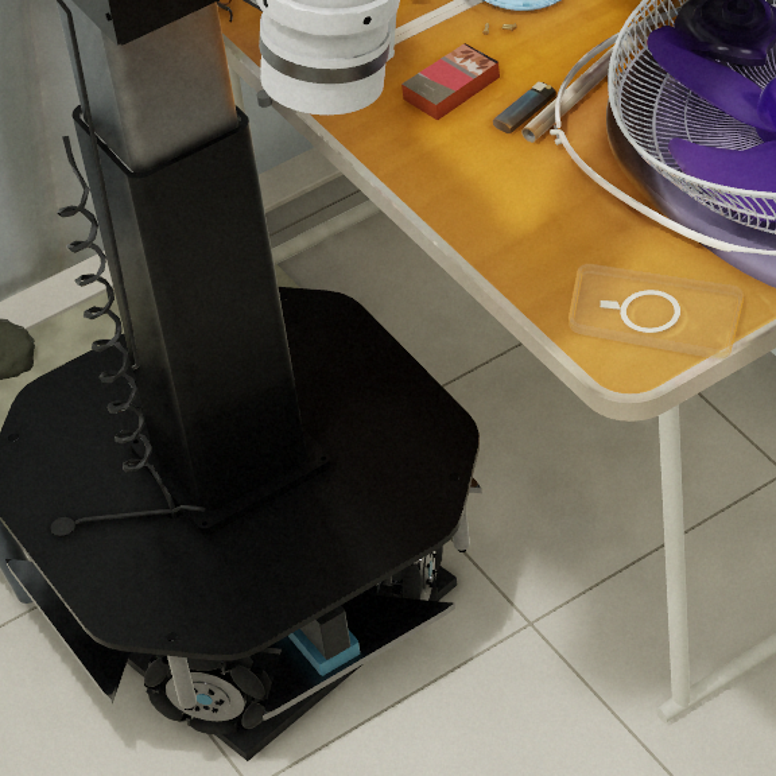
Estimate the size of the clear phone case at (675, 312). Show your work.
Actual size ~ 16.5 cm
Endpoints: (572, 294), (737, 324)
Size in the image = sqrt((737 - 572)**2 + (324 - 294)**2) = 168 px
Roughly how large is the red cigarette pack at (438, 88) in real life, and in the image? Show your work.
Actual size ~ 9.8 cm
Endpoints: (413, 106), (487, 56)
Size in the image = sqrt((487 - 413)**2 + (106 - 56)**2) = 89 px
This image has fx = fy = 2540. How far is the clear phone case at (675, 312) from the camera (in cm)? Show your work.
Distance = focal length * actual size / size in the image = 2540 * 16.5 / 168 = 249.5 cm
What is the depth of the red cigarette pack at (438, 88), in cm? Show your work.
Distance = focal length * actual size / size in the image = 2540 * 9.8 / 89 = 279.7 cm
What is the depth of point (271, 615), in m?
2.813
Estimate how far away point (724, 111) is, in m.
2.563
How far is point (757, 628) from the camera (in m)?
3.075
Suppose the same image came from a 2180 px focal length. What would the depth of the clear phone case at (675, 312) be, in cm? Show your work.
Distance = focal length * actual size / size in the image = 2180 * 16.5 / 168 = 214.1 cm
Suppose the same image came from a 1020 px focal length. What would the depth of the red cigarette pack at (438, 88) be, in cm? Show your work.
Distance = focal length * actual size / size in the image = 1020 * 9.8 / 89 = 112.3 cm
